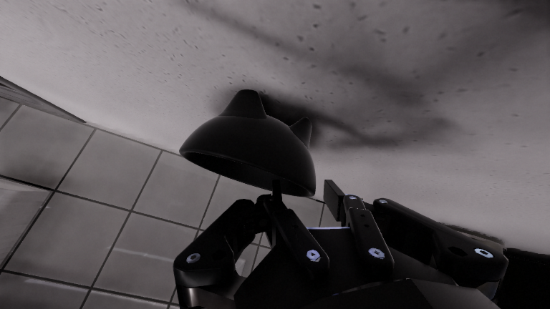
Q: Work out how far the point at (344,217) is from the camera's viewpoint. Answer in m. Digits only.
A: 0.13
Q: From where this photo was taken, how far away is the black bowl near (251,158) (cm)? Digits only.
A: 10
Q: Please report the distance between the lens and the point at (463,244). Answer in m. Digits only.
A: 0.08
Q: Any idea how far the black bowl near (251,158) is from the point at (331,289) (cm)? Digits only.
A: 7
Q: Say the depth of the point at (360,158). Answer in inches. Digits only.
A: 8
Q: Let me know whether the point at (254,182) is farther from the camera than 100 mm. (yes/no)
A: yes
